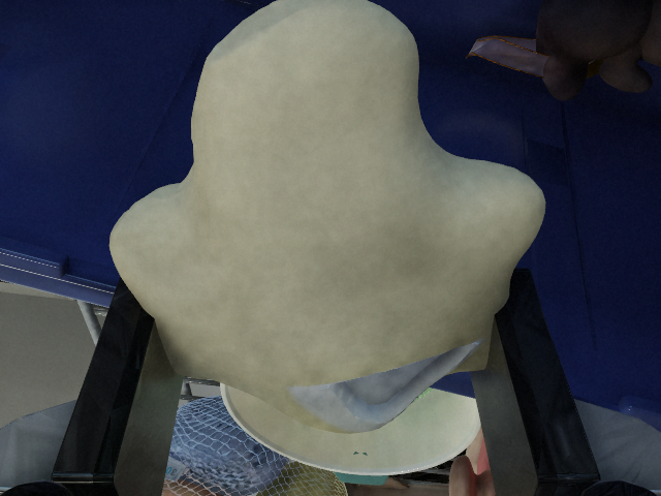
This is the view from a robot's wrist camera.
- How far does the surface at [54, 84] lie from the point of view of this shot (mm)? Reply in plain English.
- The surface at [54, 84] sits 193 mm from the camera.
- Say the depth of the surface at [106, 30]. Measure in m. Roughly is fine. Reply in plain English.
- The range from the camera to the surface at [106, 30] is 0.21 m.
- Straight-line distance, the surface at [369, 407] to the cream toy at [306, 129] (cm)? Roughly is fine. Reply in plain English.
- The 3D distance between the surface at [369, 407] and the cream toy at [306, 129] comes to 5 cm.
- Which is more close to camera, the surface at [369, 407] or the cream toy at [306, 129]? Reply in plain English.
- Measured from the camera, the closer of the surface at [369, 407] and the cream toy at [306, 129] is the cream toy at [306, 129].
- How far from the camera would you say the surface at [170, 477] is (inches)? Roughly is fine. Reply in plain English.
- The range from the camera to the surface at [170, 477] is 14 in.
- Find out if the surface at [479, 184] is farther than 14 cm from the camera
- No.
